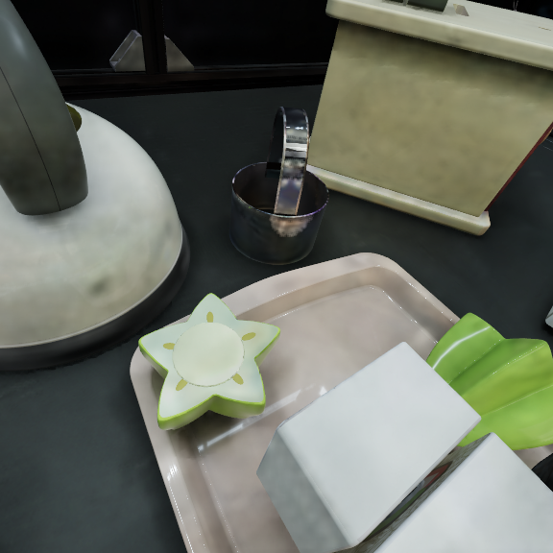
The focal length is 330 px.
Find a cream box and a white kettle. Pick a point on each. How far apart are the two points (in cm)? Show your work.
Cream box: pixel (460, 100), depth ≈ 19.5 cm
White kettle: pixel (37, 266), depth ≈ 11.2 cm
Offset in the image plane ≈ 21.6 cm
Depth offset = 19.5 − 11.2 = 8.3 cm
Straight-line distance = √(offset in the image plane² + depth offset²) = √(21.6² + 8.3²) = 23.1 cm
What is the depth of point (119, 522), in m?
0.11
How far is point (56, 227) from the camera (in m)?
0.11
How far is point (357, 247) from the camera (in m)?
0.21
